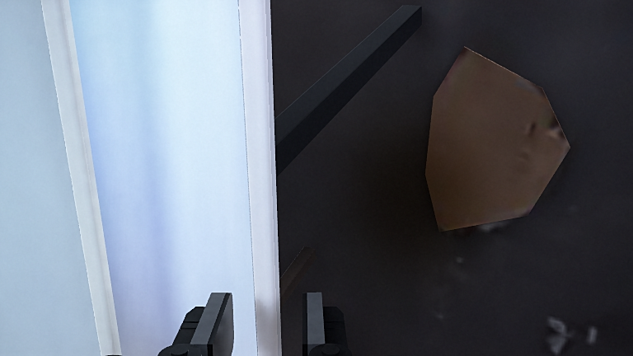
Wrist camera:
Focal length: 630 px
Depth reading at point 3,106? 10.3 inches
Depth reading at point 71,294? 11.9 inches
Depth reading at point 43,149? 10.4 inches
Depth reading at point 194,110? 9.0 inches
